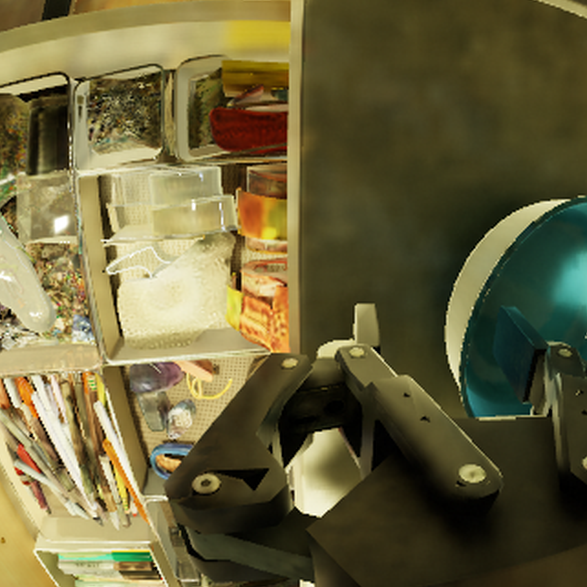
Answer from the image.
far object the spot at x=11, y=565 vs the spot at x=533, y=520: The spot at x=11, y=565.
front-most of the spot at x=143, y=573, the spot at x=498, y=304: The spot at x=498, y=304.
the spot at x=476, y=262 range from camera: 150 millimetres.
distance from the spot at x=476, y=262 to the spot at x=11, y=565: 570 millimetres.
